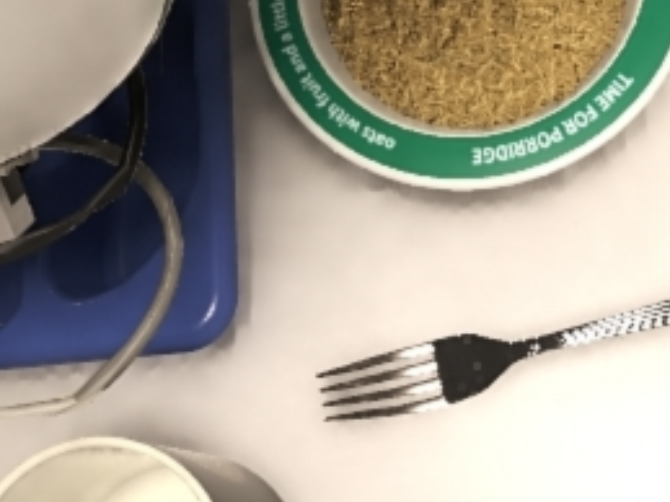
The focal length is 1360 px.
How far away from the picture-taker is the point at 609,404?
0.50 meters

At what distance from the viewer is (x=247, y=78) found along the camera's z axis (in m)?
0.56

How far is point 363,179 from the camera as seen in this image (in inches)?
21.34

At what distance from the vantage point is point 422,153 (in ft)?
1.60

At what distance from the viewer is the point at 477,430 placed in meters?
0.51

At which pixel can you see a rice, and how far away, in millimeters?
[575,14], 500 millimeters

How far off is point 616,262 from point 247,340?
5.78 inches

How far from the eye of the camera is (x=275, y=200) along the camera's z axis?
0.55 meters

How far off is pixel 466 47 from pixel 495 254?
80 mm

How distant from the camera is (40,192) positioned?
52.1cm

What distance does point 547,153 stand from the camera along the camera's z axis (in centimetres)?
47.7

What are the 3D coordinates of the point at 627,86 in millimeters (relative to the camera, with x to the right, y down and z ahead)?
(103, -58, 474)

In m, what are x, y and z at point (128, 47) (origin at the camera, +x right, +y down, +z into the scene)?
(-0.037, -0.037, 0.257)

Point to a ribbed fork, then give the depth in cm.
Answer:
[453,355], 51.5 cm
